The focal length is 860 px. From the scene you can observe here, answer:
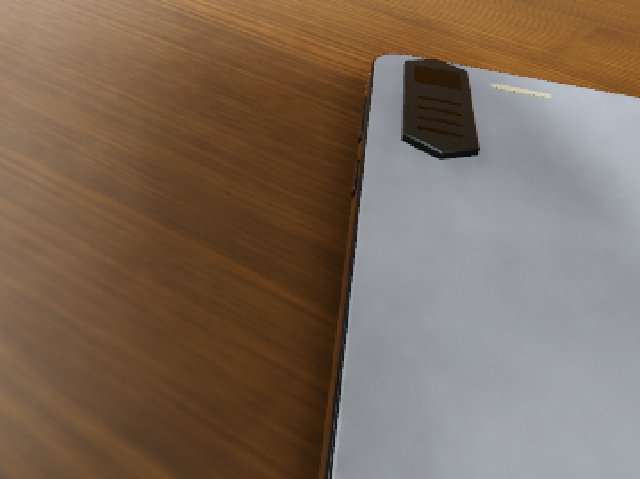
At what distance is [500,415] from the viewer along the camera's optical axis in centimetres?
10.7

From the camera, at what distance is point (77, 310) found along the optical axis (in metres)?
0.117

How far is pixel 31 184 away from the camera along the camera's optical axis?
14.1cm

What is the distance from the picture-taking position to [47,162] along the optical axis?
0.485 ft

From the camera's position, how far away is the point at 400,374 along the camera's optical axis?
0.109m

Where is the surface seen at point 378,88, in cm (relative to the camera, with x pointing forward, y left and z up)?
(18.3, -1.2, 3.2)

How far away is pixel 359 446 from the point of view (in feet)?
0.320

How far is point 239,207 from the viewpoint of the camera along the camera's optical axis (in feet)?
0.485

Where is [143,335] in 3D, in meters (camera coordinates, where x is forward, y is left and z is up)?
(0.116, 0.024, -0.013)

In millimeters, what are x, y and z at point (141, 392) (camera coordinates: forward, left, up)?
(107, 23, -19)

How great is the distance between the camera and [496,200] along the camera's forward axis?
151 mm

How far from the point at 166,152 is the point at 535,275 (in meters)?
0.069

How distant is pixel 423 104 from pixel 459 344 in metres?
0.073

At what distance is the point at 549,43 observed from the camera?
0.827 ft
